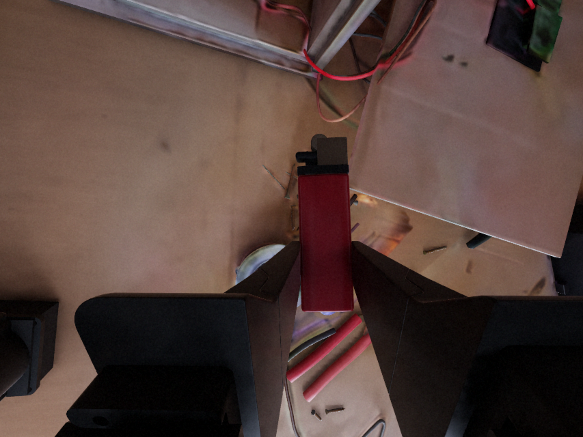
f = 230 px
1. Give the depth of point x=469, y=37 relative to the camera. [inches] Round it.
About 7 inches.
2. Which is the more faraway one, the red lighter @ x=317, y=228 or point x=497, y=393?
The red lighter @ x=317, y=228.
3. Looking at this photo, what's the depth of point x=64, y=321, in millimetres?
About 209 millimetres.
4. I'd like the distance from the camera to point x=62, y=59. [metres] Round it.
About 0.18 metres.
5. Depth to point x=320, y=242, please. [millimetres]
About 103 millimetres.
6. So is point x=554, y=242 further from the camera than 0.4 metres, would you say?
No.
